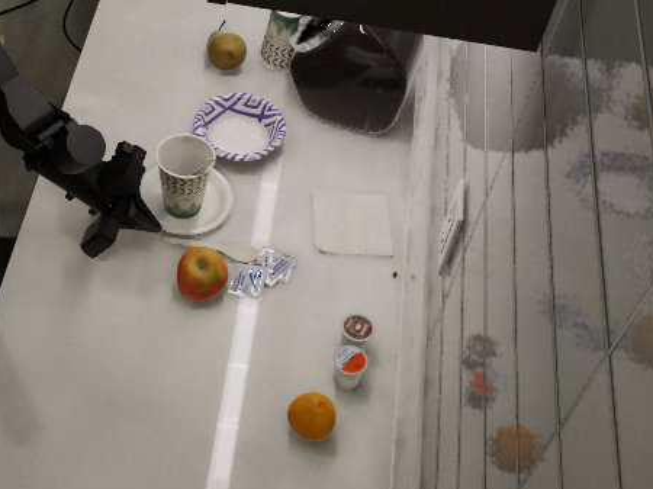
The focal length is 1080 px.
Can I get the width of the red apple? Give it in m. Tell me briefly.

Looks like 0.08 m.

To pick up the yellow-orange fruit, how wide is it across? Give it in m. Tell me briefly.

0.07 m wide.

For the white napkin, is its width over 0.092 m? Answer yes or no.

Yes

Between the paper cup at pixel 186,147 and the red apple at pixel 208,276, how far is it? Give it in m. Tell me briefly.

I'd say 0.22 m.

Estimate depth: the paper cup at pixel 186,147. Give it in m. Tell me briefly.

The depth is 1.64 m.

